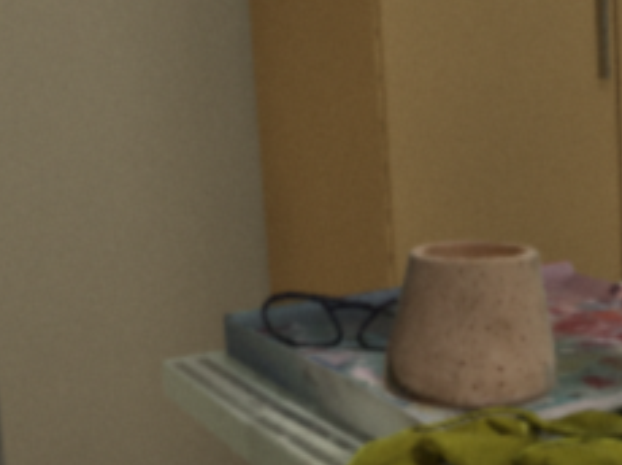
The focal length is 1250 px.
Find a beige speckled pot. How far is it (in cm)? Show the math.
Location: (447, 352)
Edge pixels: (392, 324), (551, 324)
Size in the image = 551 − 392 = 159 px
Physical size ≈ 9.8 cm
Distance from the camera = focal length × physical size ÷ size in the image = 1250 × 9.8 ÷ 159 = 77.0 cm
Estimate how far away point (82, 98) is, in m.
2.056
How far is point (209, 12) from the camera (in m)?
2.149
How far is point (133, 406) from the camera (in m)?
2.148
